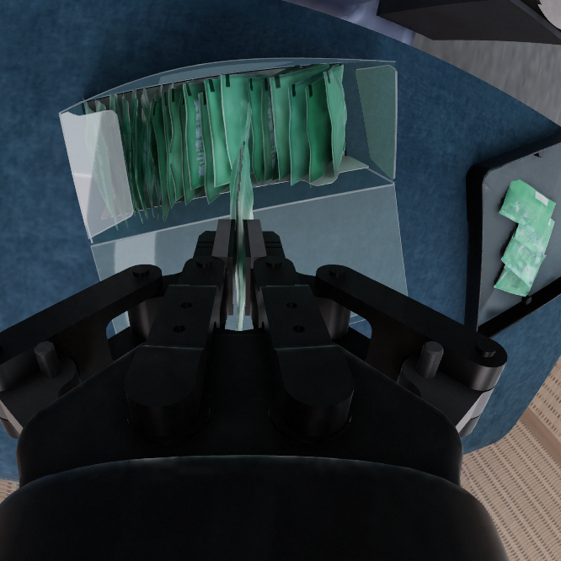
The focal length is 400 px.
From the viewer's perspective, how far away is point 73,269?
358 millimetres

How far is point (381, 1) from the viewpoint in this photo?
595 millimetres

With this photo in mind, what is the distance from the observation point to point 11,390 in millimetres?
73

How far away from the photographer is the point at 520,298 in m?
0.574

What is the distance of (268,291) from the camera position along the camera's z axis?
0.310ft

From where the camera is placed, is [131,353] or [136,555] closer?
[136,555]

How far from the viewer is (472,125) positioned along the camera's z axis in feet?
1.327

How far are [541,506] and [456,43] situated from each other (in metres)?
1.503

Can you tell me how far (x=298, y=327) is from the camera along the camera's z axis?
3.28 inches

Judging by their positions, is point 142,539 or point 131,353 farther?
point 131,353

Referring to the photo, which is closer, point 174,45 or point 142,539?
point 142,539

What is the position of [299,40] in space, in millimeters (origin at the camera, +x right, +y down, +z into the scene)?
(20, -215, 313)

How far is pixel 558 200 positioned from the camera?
0.507 metres

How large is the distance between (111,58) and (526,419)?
157.1cm

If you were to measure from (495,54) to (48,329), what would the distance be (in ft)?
5.077

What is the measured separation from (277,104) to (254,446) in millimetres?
284

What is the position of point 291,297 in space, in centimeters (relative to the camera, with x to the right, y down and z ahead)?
(0.2, 0.4, 9.3)

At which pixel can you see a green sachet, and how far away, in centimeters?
[139,125], 25.5 centimeters
